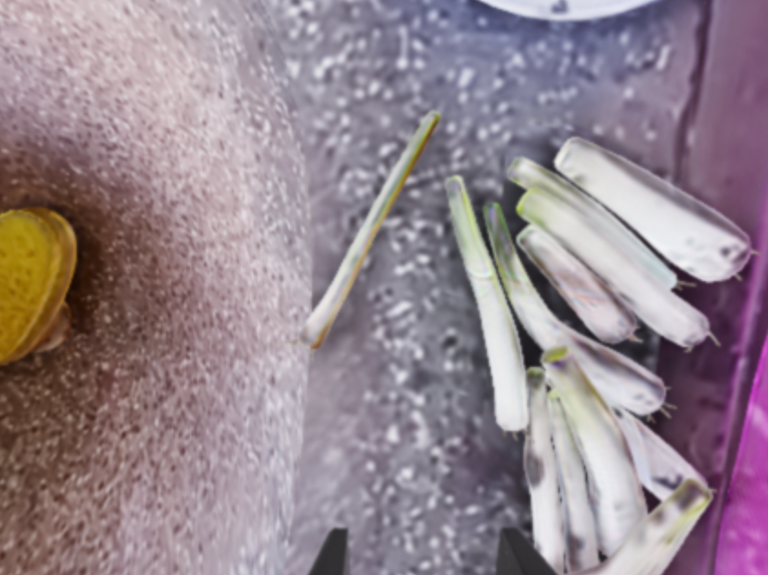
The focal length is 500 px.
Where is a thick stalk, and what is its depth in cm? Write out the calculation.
Position in the image: (684, 238)
Edge pixels: (562, 148), (740, 268)
Span in pixels = √((740 - 562)² + (268 - 148)²) = 215 px
True span ≈ 5.6 cm
Depth = focal length · true span / span in pixels = 500 · 5.6 / 215 = 13.0 cm
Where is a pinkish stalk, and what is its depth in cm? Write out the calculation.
Position in the image: (584, 302)
Edge pixels: (521, 231), (631, 341)
Span in pixels = √((631 - 521)² + (341 - 231)²) = 156 px
True span ≈ 4.7 cm
Depth = focal length · true span / span in pixels = 500 · 4.7 / 156 = 15.1 cm
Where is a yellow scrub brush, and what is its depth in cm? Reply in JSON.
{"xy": [0, 287], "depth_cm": 34.6}
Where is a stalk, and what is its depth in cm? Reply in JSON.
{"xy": [321, 322], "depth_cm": 14.2}
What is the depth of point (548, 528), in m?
0.142
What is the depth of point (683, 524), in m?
0.126
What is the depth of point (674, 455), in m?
0.141
